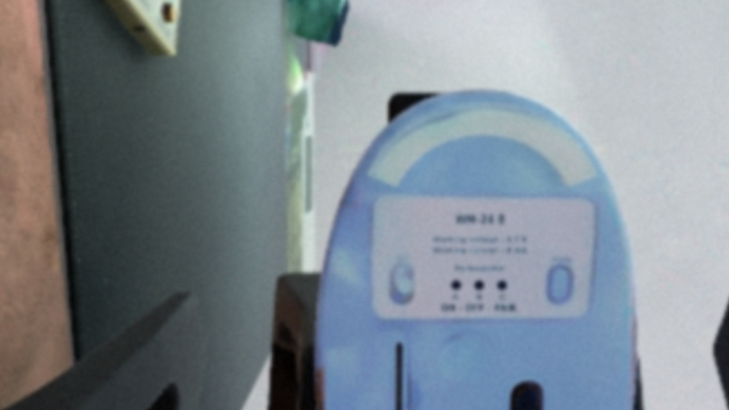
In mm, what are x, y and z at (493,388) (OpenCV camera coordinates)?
(25, 35, 125)

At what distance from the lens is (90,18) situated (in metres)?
0.245

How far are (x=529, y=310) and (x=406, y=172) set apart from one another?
0.112ft

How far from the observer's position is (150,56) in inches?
11.82

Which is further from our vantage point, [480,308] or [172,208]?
[172,208]

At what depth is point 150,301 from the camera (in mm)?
305

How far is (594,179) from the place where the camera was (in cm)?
11.7

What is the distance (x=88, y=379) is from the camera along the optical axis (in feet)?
0.274

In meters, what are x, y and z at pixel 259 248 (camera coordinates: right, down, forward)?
(-0.079, 0.033, 0.521)

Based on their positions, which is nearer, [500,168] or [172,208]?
[500,168]

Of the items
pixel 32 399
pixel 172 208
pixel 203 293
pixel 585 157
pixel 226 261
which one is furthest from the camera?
pixel 226 261

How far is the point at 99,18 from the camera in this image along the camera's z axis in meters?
0.252

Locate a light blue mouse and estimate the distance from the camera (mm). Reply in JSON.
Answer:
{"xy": [507, 364], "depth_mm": 124}

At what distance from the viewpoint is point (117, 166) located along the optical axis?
269 mm

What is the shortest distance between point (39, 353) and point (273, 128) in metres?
0.372

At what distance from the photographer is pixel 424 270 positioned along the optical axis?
0.122 meters

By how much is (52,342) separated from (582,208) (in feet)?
0.567

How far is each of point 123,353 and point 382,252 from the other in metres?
0.048
